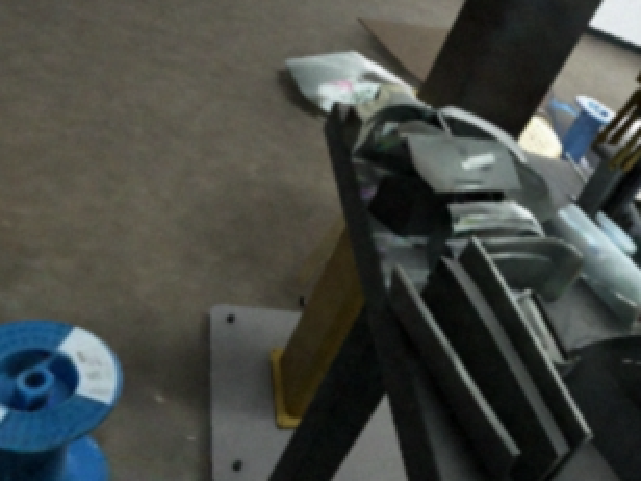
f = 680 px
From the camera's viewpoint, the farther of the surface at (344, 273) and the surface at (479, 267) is the surface at (344, 273).
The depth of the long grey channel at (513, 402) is 37.5 cm.
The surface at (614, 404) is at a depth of 40.7 cm.
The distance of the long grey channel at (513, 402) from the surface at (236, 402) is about 113.4 cm.
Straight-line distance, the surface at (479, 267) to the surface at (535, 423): 10.7 cm.
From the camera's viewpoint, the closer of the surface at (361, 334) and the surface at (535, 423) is the surface at (535, 423).
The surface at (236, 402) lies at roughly 145.5 cm from the camera.
